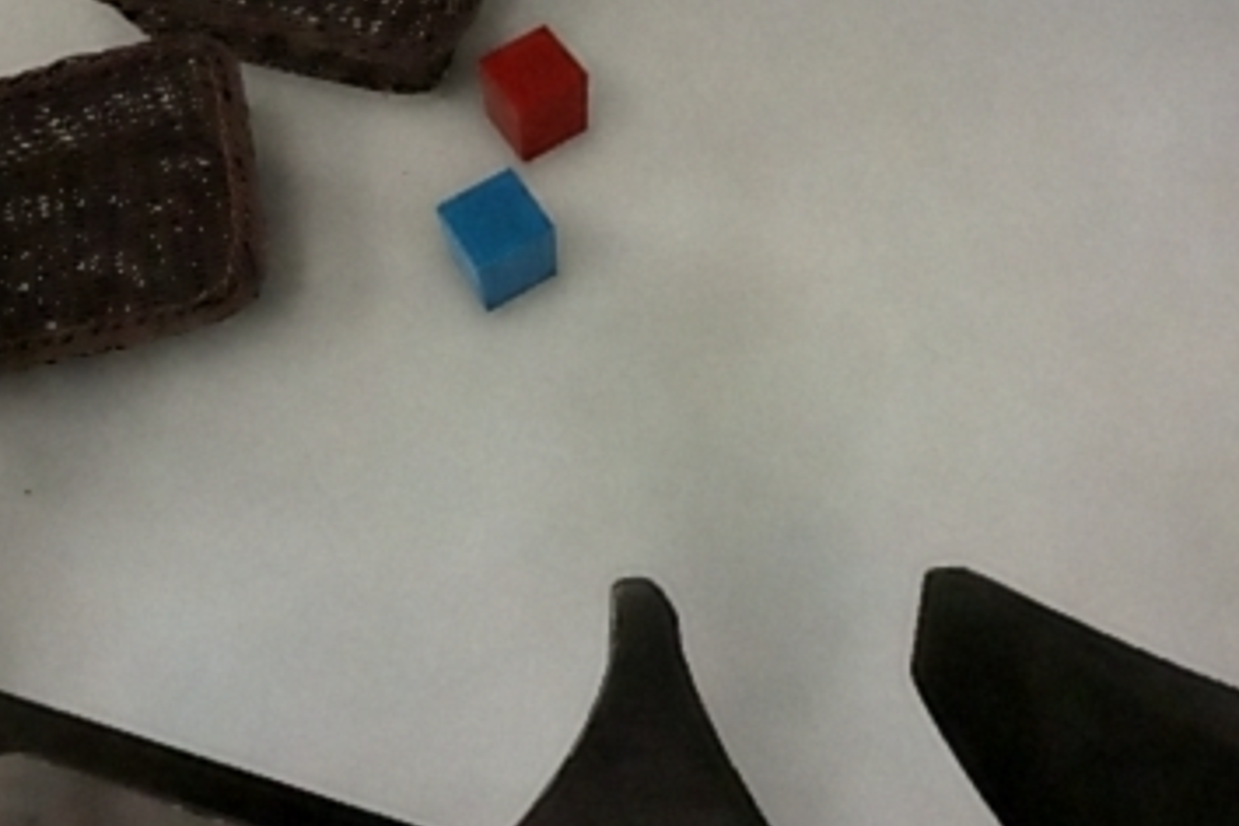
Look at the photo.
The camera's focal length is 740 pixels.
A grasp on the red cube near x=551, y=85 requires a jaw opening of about 6.9 cm.
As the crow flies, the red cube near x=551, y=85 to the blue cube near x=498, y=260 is 12.2 cm.
